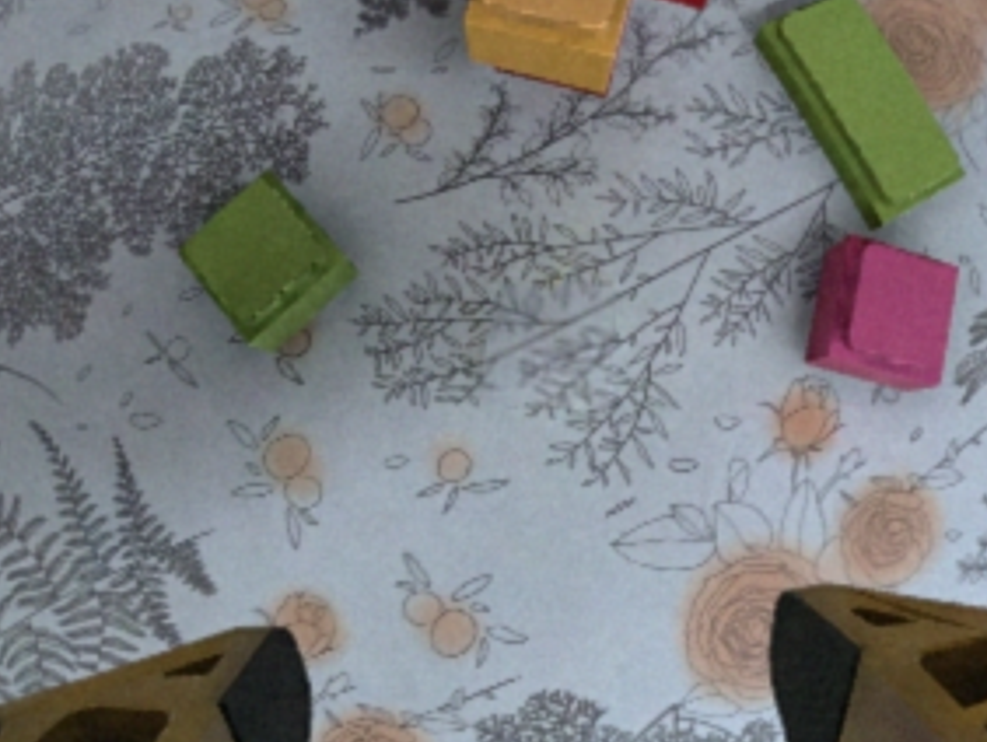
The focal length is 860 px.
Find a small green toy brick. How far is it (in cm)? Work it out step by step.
Pixel: (271, 239)
Edges: (218, 307), (314, 221)
Size in pixels = sqrt((314 - 218)**2 + (307 - 221)**2) = 129 px
Actual size ~ 3.2 cm
Distance from the camera = focal length * actual size / size in pixels = 860 * 3.2 / 129 = 21.3 cm
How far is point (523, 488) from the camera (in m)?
0.213
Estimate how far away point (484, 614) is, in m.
0.208
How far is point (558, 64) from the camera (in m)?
0.178
